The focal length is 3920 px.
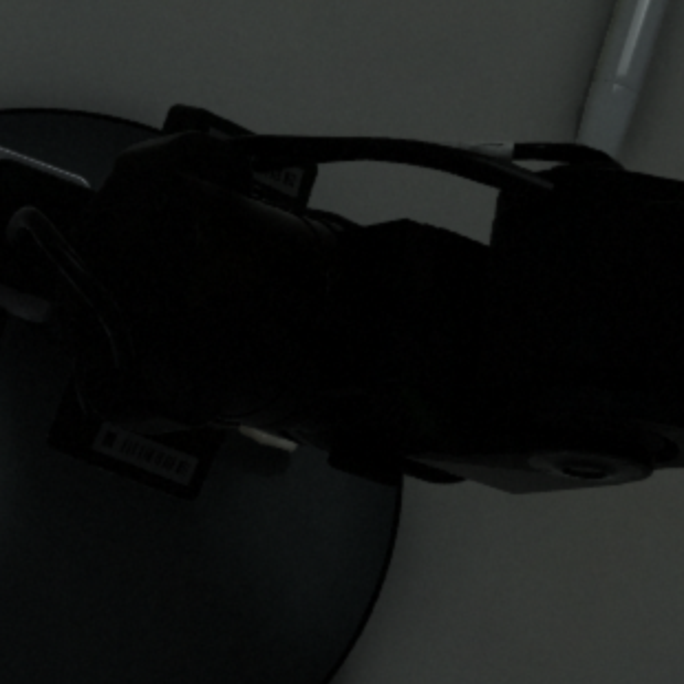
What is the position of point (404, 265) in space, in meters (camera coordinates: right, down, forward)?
(0.016, -0.020, 1.020)

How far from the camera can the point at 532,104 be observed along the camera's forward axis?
126.4 centimetres

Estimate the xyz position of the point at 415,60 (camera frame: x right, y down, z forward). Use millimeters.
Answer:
(24, -91, 1265)

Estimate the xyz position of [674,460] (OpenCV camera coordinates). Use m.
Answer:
(0.086, 0.031, 1.022)

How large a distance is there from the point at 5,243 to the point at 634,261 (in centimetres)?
18.2

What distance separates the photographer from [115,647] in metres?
1.20

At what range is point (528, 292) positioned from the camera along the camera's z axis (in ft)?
3.28

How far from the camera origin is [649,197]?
1002mm

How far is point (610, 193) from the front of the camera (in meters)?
1.00

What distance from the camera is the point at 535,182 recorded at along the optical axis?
1000 millimetres

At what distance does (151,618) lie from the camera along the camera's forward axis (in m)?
1.20

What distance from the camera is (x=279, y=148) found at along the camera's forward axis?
1.03 metres

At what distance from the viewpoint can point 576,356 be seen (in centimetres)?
99.0
